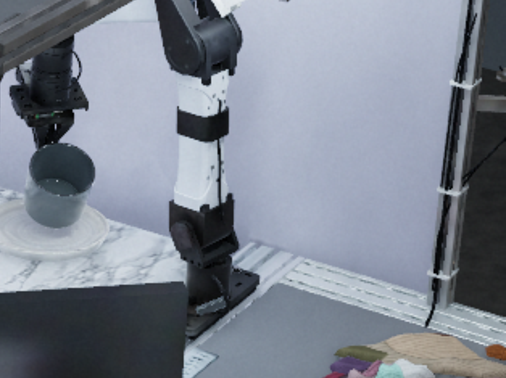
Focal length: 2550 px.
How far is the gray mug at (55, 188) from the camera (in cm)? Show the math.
Physical size ≈ 12.4 cm
Opposite edges: (43, 225), (70, 144)
Size in the image = √((70 - 43)² + (225 - 144)²) = 85 px
Distance from the camera = focal length · physical size / size in the image = 2550 · 12.4 / 85 = 372.0 cm
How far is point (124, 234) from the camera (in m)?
3.739
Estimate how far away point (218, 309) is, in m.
3.513
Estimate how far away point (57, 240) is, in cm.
369.5
